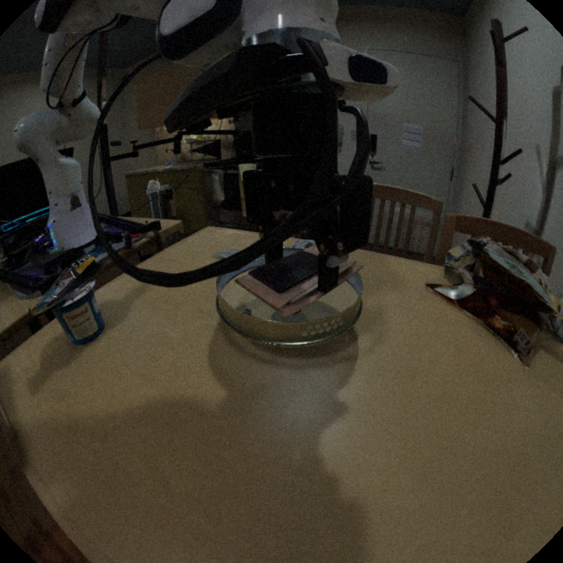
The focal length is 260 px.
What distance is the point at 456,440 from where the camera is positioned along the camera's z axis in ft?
0.652

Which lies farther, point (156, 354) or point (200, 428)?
point (156, 354)

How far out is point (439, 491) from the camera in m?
0.155

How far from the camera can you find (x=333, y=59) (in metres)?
0.134

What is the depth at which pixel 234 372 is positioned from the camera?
11.92 inches

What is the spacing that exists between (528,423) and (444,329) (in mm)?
213

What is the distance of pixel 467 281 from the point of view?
47.4 centimetres

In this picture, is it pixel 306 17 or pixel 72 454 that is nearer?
pixel 306 17

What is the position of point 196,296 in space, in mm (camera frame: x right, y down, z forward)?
(-155, 27, 448)

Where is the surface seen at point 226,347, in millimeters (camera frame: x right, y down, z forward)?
(-75, 91, 342)

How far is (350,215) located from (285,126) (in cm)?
8.1

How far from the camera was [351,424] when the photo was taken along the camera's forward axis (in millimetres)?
238

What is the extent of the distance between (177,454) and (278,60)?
0.311 metres

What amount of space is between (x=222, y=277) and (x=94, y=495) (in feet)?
1.075

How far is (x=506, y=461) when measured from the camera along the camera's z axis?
0.156 metres

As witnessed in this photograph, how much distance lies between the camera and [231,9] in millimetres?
117

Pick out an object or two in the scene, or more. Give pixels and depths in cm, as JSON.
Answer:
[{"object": "blue cup", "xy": [89, 322], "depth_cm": 32.0}, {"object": "snack bag", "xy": [498, 268], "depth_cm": 38.0}, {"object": "coat stand", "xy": [501, 102], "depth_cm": 58.4}, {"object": "chair", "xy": [378, 191], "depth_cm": 99.5}, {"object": "pink rectangular slab", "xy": [272, 286], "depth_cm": 22.8}]

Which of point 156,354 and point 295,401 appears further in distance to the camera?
point 156,354
